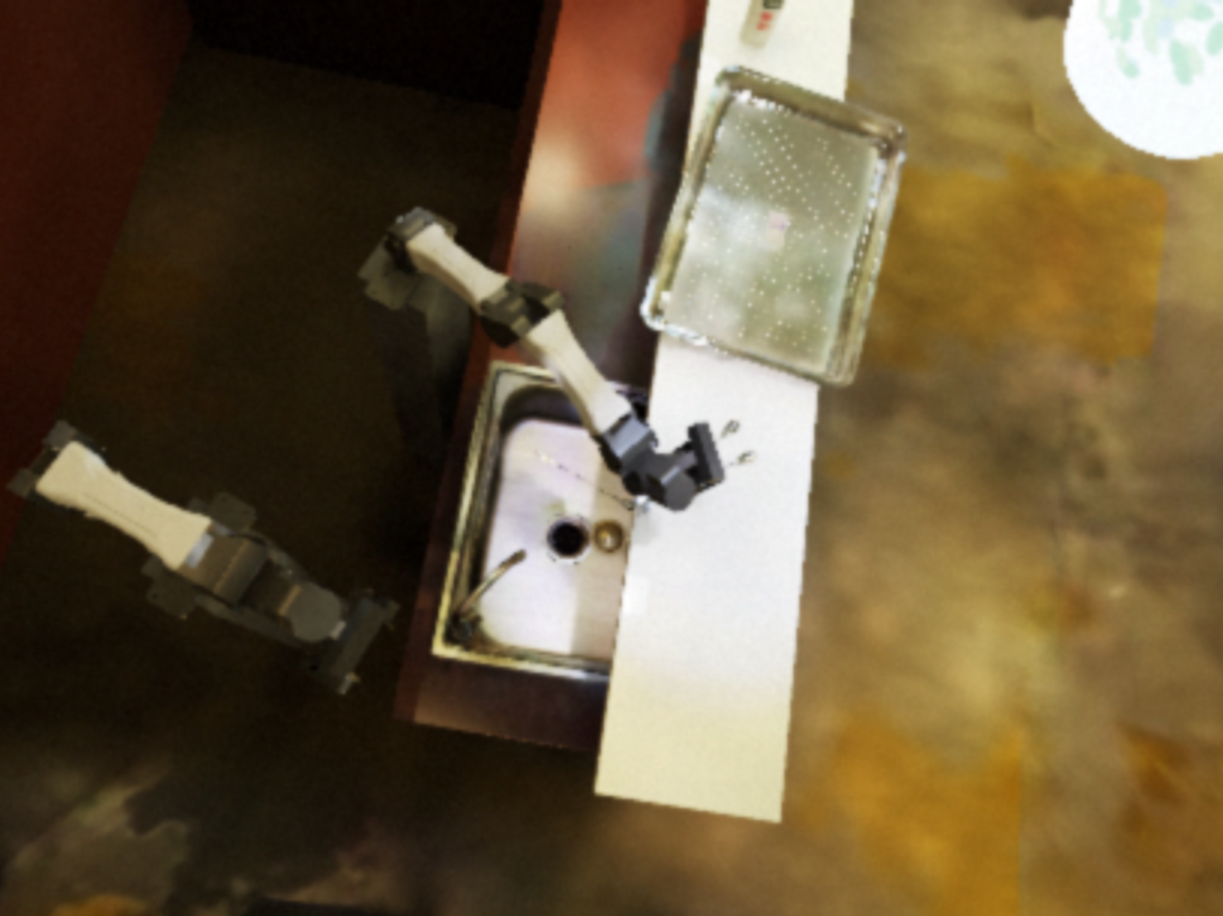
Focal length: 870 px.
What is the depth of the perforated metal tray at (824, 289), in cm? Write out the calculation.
True size ≈ 39.2 cm
Edges: (679, 192), (880, 258)
Size in pixels = √((880 - 679)² + (258 - 192)²) = 212 px
Distance = focal length · true size / size in pixels = 870 · 39.2 / 212 = 160.9 cm
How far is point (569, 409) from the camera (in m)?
1.87
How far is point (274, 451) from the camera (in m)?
2.46
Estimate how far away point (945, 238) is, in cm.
289.8
